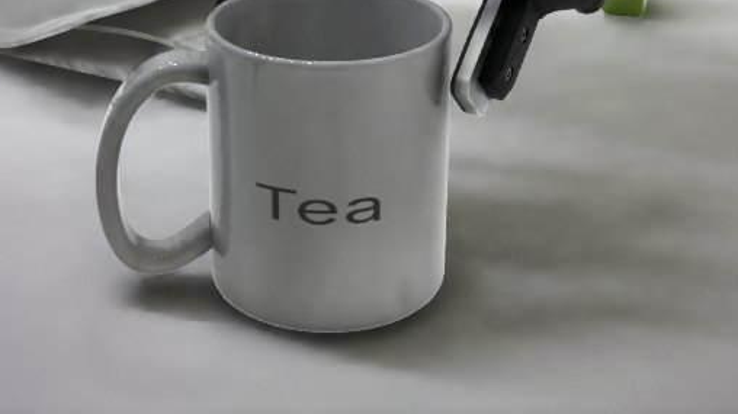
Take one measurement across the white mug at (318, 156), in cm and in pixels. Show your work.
Physical span ≈ 11.6 cm
Endpoints: (97, 149), (447, 161)
Span in pixels = √((447 - 97)² + (161 - 149)²) = 350 px
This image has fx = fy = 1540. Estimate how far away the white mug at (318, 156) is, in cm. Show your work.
Distance from the camera = focal length × physical span / span in pixels = 1540 × 11.6 / 350 = 51.0 cm
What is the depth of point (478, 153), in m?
0.643
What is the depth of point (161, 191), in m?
0.609
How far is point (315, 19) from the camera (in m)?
0.547
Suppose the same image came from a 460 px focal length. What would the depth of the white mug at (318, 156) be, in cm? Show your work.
Distance from the camera = focal length × physical span / span in pixels = 460 × 11.6 / 350 = 15.2 cm
